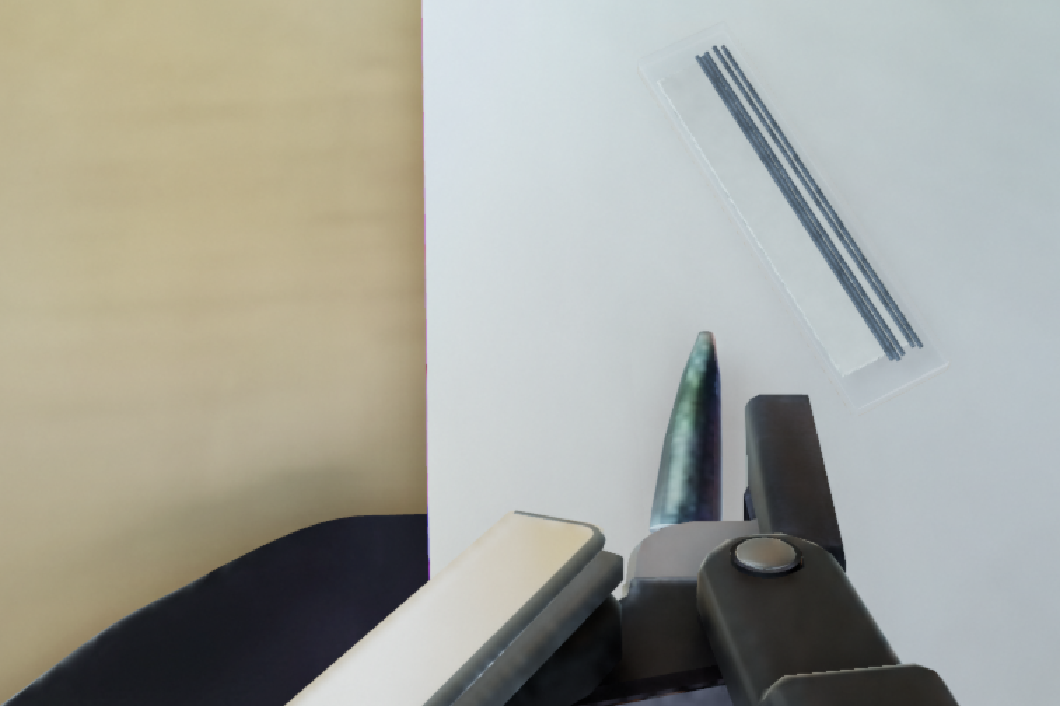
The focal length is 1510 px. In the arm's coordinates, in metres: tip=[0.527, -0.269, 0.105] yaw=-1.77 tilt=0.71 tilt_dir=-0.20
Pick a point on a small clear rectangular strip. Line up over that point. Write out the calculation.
Small clear rectangular strip: pixel (822, 252)
Spot straight below the gripper: (904, 555)
Offset right in the image ~ -0.010 m
Offset up in the image ~ 0.044 m
Image right, in the arm's axes = (cos(yaw), sin(yaw)) = (cos(-1.77), sin(-1.77)) = (-0.198, -0.980)
Image up, in the arm's axes = (-sin(yaw), cos(yaw)) = (0.980, -0.198)
Move = offset right * image right + offset up * image up = -0.010 * (-0.198, -0.980) + 0.044 * (0.980, -0.198) = (0.045, 0.001) m
Target = tip + move = (0.527, -0.269) + (0.045, 0.001) = (0.572, -0.268) m
Distance to move = sqrt(0.045**2 + 0.001**2) = 0.045 m
Lined up to begin with (within 0.02 m)? 0.045 >= 0.02, so no
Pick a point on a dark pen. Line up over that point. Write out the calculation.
Dark pen: pixel (685, 464)
Spot straight below the gripper: (904, 555)
Offset right in the image ~ -0.031 m
Offset up in the image ~ 0.010 m
Image right, in the arm's axes = (cos(yaw), sin(yaw)) = (cos(-1.77), sin(-1.77)) = (-0.198, -0.980)
Image up, in the arm's axes = (-sin(yaw), cos(yaw)) = (0.980, -0.198)
Move = offset right * image right + offset up * image up = -0.031 * (-0.198, -0.980) + 0.010 * (0.980, -0.198) = (0.016, 0.028) m
Target = tip + move = (0.527, -0.269) + (0.016, 0.028) = (0.543, -0.241) m
Distance to move = sqrt(0.016**2 + 0.028**2) = 0.032 m
Lined up to begin with (within 0.02 m)? 0.032 >= 0.02, so no
